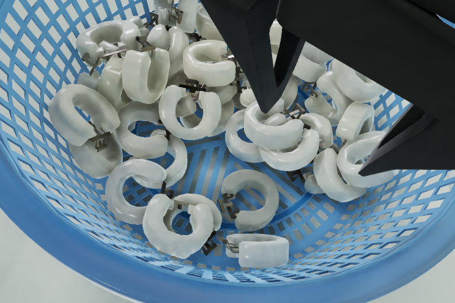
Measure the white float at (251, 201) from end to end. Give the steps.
Physical size ≈ 4.1 cm
Edge pixels: (227, 176), (270, 221)
Apparent size = √((270 − 227)² + (221 − 176)²) = 62 px
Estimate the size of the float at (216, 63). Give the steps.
Physical size ≈ 3.6 cm
Edge pixels: (183, 63), (235, 63)
Apparent size = 235 − 183 = 52 px
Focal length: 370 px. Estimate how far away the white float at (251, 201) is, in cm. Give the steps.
Depth = focal length × physical size / apparent size = 370 × 4.1 / 62 = 24.5 cm
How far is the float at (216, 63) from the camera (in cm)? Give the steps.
Depth = focal length × physical size / apparent size = 370 × 3.6 / 52 = 25.6 cm
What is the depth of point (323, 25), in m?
0.09
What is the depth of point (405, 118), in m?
0.15
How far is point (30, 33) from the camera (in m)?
0.21
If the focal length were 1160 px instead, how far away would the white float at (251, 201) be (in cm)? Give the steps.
Depth = focal length × physical size / apparent size = 1160 × 4.1 / 62 = 76.7 cm
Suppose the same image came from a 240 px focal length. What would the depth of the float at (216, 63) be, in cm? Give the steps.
Depth = focal length × physical size / apparent size = 240 × 3.6 / 52 = 16.6 cm
